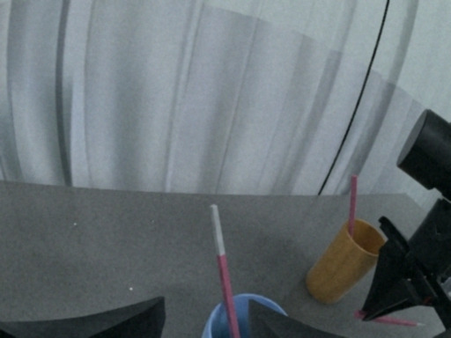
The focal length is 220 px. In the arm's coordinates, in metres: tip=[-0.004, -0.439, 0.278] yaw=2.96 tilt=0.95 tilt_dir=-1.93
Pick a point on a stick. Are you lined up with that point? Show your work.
Stick: pixel (230, 311)
Where the gripper would land if it went straight down: below the picture
Offset right in the picture ≈ 0.038 m
Offset up in the picture ≈ 0.051 m
Picture right, in the arm's axes = (cos(yaw), sin(yaw)) = (cos(2.96), sin(2.96)) = (-0.984, 0.181)
Picture up, in the arm's axes = (-sin(yaw), cos(yaw)) = (-0.181, -0.984)
Move = offset right * picture right + offset up * picture up = 0.038 * (-0.984, 0.181) + 0.051 * (-0.181, -0.984) = (-0.047, -0.043) m
Target = tip + move = (-0.004, -0.439) + (-0.047, -0.043) = (-0.051, -0.482) m
Length of the move = sqrt((-0.047)^2 + (-0.043)^2) = 0.064 m
Lined up (within 0.02 m)? 0.064 >= 0.02, so no
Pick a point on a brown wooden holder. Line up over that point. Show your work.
Brown wooden holder: pixel (347, 265)
Where the gripper would land if it went straight down: below the picture
Offset right in the picture ≈ 0.211 m
Offset up in the picture ≈ 0.125 m
Picture right, in the arm's axes = (cos(yaw), sin(yaw)) = (cos(2.96), sin(2.96)) = (-0.984, 0.181)
Picture up, in the arm's axes = (-sin(yaw), cos(yaw)) = (-0.181, -0.984)
Move = offset right * picture right + offset up * picture up = 0.211 * (-0.984, 0.181) + 0.125 * (-0.181, -0.984) = (-0.230, -0.085) m
Target = tip + move = (-0.004, -0.439) + (-0.230, -0.085) = (-0.234, -0.524) m
Length of the move = sqrt((-0.230)^2 + (-0.085)^2) = 0.245 m
Lined up before the move (within 0.02 m)? 0.245 >= 0.02, so no
